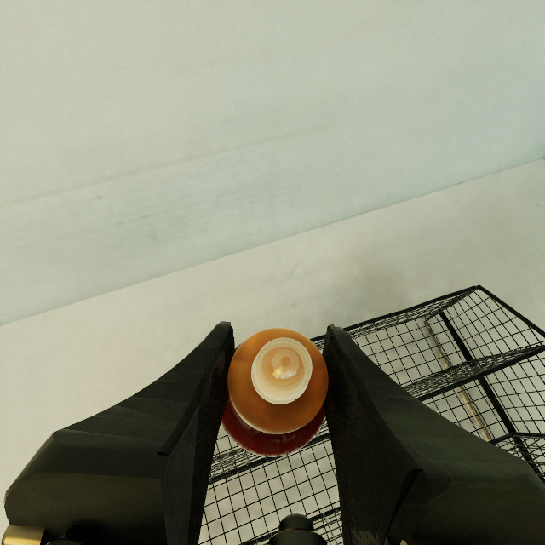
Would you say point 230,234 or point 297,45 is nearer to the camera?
point 297,45

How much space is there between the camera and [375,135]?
1.102ft

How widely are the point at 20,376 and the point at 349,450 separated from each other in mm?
458

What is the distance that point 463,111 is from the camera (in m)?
0.352

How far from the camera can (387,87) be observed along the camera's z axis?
0.932 ft

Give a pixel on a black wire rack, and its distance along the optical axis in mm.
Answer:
(479, 419), 362 mm

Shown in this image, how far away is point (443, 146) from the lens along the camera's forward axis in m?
0.399

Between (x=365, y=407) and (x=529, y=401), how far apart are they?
1.430ft

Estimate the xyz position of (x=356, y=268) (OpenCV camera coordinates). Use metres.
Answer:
(0.119, -0.005, 0.445)

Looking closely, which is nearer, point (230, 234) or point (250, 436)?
point (250, 436)

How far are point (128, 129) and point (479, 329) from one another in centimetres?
45.5

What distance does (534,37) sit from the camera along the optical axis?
0.955ft

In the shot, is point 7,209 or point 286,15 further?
point 7,209

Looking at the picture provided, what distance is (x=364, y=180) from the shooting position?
404 mm

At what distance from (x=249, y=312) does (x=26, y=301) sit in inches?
10.77

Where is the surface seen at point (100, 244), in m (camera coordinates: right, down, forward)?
(-0.186, -0.030, 0.339)

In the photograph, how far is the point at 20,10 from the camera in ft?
0.524

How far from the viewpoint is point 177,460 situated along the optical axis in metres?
0.052
